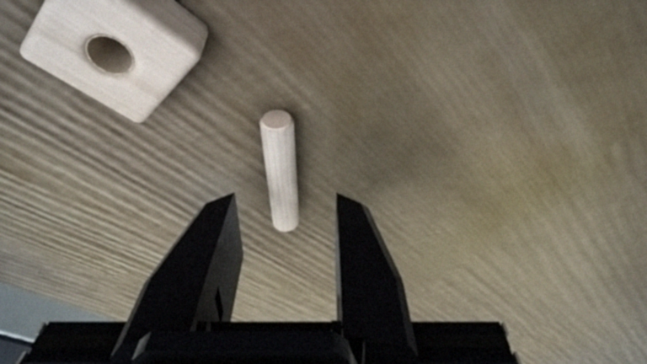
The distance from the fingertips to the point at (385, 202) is 0.040 meters.
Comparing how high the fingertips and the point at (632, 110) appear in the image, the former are lower.
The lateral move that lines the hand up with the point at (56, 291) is 0.114 meters left.
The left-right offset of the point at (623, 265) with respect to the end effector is 0.142 meters right.
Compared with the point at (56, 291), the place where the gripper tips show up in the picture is higher.
